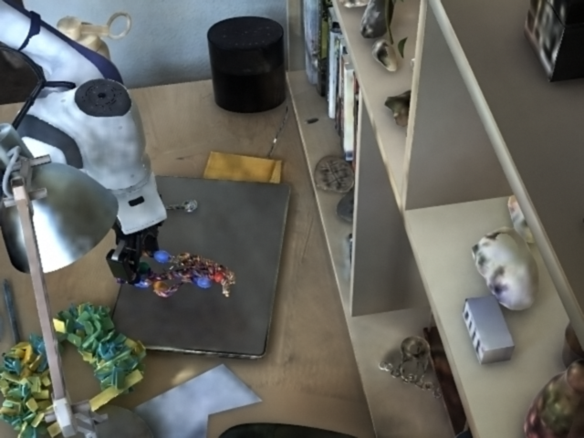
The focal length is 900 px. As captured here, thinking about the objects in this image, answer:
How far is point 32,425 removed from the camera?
49.07 inches

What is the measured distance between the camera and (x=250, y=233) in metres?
1.502

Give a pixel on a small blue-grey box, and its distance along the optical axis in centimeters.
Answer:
(492, 334), 78.2 centimeters

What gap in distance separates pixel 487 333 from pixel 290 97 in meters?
1.038

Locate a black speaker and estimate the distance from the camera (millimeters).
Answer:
[255, 78], 1656 millimeters

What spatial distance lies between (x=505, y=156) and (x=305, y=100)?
45.59 inches

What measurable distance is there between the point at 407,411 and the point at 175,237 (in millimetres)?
485

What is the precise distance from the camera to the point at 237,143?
166.8 centimetres

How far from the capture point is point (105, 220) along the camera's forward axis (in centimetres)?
106.2

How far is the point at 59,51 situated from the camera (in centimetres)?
124.1

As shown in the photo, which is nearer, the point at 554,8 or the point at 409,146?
the point at 554,8

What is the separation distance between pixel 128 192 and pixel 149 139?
18.74 inches

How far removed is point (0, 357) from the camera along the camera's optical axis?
137.6 cm

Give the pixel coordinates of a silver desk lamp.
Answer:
(77,205)

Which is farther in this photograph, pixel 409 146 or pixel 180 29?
pixel 180 29

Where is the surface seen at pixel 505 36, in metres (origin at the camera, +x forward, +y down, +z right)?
(0.655, -0.133, 0.155)

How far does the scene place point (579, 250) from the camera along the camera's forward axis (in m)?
0.525

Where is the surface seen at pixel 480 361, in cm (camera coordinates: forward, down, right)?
(78.8, 12.5, 16.5)

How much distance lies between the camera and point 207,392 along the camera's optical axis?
1.327 metres

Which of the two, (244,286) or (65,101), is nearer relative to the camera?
(65,101)
